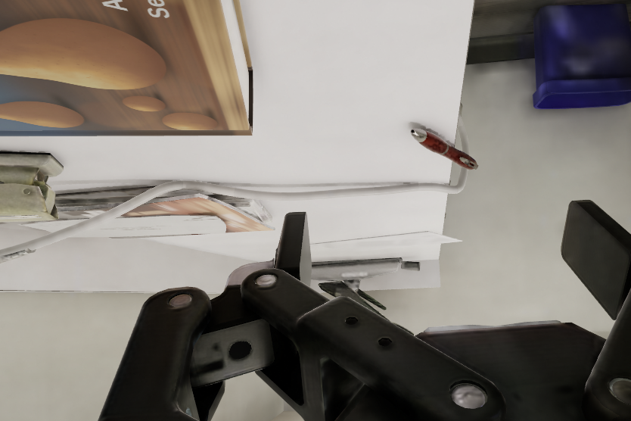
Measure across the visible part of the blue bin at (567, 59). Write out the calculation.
True size ~ 35.7 cm
Edge pixels: (587, 4), (589, 107)
Size in the image = sqrt((589 - 587)**2 + (107 - 4)**2) = 103 px
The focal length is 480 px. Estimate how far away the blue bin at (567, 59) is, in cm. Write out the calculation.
Depth = focal length * true size / size in the image = 480 * 35.7 / 103 = 166.4 cm
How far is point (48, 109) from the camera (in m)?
0.214
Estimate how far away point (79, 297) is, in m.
0.795
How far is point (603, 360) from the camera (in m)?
0.082
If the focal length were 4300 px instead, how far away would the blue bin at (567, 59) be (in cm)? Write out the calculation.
Depth = focal length * true size / size in the image = 4300 * 35.7 / 103 = 1490.4 cm
